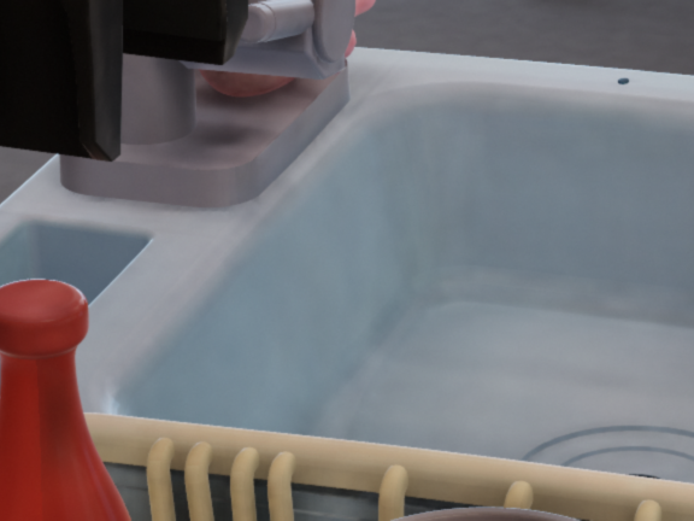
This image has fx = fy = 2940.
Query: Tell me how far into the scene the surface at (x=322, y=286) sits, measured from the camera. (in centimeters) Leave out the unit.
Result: 73.7
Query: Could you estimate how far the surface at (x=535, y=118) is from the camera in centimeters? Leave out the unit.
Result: 77.6
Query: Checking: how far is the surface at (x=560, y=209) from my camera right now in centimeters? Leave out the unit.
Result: 78.1
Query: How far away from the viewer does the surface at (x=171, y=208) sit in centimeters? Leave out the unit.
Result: 71.4
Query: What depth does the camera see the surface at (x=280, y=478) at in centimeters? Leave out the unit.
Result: 57.4
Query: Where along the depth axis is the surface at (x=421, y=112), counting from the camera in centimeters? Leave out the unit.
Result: 78.0
